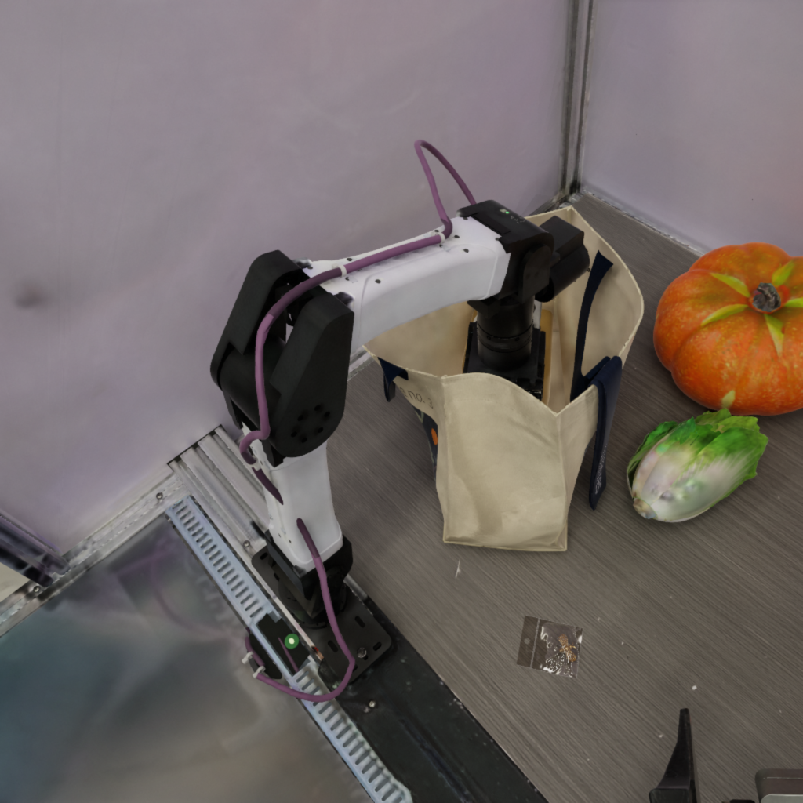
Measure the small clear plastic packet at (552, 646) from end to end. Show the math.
Real span ≈ 6.5 cm
Edge pixels: (520, 640), (580, 652)
Span in the image = √((580 - 520)² + (652 - 640)²) = 61 px
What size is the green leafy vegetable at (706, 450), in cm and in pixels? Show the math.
Real span ≈ 17.4 cm
Edge pixels: (633, 500), (756, 418)
Span in the image = √((756 - 633)² + (500 - 418)²) = 148 px
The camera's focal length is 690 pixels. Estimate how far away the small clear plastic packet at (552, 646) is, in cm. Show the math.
Distance = focal length · real span / span in the image = 690 · 6.5 / 61 = 73.5 cm
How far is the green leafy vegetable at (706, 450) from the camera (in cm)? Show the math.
Distance = focal length · real span / span in the image = 690 · 17.4 / 148 = 81.1 cm
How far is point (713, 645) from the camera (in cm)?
74.4
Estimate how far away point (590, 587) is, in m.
0.797
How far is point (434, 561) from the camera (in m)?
0.841
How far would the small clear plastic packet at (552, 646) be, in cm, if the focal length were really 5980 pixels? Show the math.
Distance = focal length · real span / span in the image = 5980 · 6.5 / 61 = 637.2 cm
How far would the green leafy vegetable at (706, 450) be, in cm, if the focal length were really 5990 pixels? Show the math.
Distance = focal length · real span / span in the image = 5990 · 17.4 / 148 = 704.2 cm
